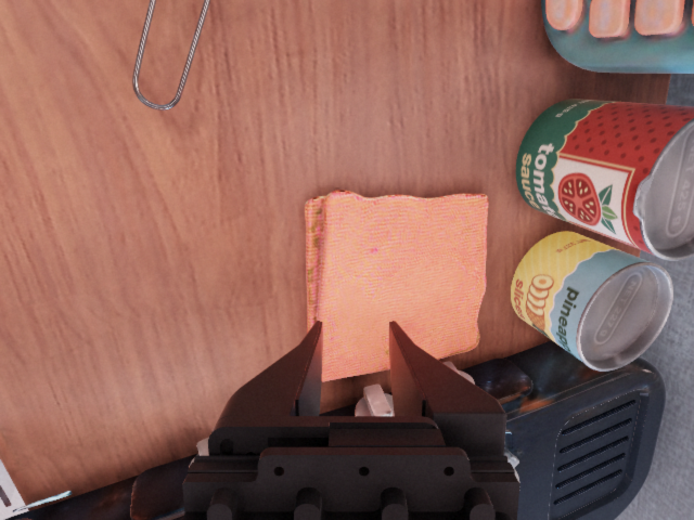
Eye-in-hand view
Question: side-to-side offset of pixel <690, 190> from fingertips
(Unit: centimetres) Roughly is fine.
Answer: right by 15

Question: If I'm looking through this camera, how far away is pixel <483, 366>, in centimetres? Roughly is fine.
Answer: 30

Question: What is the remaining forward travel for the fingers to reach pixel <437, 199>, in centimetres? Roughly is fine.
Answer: 5

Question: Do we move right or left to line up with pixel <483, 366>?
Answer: right

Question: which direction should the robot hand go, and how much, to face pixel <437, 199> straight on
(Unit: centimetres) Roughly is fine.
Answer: right by 4 / up by 6

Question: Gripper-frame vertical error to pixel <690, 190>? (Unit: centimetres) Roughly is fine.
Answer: up by 6

